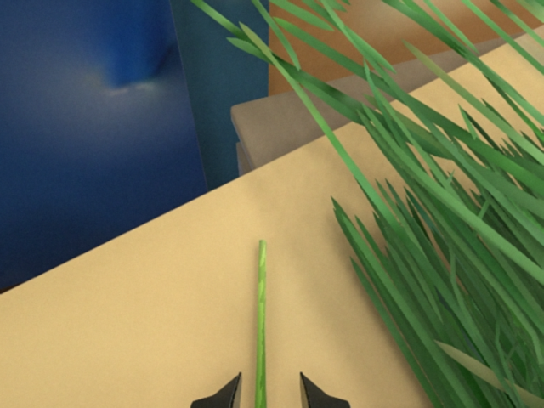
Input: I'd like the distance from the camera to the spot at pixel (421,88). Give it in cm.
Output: 27.0 centimetres
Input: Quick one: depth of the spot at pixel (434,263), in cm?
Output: 16.3 centimetres
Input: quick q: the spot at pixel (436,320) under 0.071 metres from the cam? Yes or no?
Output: No
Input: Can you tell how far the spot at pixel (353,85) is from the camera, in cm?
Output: 31.1 centimetres
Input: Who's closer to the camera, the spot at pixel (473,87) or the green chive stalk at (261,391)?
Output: The green chive stalk at (261,391)
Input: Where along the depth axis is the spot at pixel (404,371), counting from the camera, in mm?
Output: 178 millimetres
